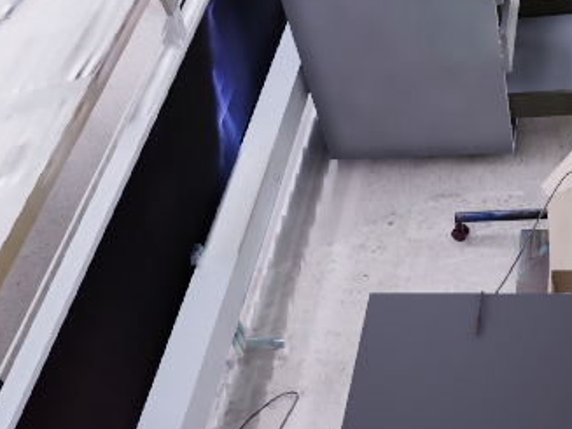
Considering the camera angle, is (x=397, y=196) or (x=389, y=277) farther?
(x=397, y=196)

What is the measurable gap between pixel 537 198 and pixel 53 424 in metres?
1.658

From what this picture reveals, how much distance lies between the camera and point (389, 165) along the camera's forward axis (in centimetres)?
328.2

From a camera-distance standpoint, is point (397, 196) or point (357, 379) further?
point (397, 196)

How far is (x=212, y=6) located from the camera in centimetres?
285.1

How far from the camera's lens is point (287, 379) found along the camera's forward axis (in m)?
2.775

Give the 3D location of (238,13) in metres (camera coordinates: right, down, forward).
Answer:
(-0.143, -0.616, 3.035)

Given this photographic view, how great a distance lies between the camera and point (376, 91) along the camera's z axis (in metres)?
3.038

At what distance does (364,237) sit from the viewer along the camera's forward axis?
3.081 metres

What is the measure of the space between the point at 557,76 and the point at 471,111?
1.090ft

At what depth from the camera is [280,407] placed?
8.905 ft

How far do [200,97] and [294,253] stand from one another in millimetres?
633

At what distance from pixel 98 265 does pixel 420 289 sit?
1.049 metres

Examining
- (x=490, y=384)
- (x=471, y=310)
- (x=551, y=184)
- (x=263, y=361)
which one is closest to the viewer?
(x=490, y=384)

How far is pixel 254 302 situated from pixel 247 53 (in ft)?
2.552

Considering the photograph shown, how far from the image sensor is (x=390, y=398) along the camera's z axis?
5.592 ft

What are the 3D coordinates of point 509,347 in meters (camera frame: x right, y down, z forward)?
(0.398, 0.236, 1.710)

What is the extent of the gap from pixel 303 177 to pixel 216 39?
26.37 inches

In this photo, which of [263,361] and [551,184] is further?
[263,361]

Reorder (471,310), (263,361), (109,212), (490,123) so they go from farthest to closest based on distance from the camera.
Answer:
(490,123) → (263,361) → (109,212) → (471,310)

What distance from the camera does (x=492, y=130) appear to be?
3046 mm

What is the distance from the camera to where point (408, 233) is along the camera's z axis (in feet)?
9.979

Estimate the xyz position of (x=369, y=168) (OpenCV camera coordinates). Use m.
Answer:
(0.284, -0.154, 3.295)
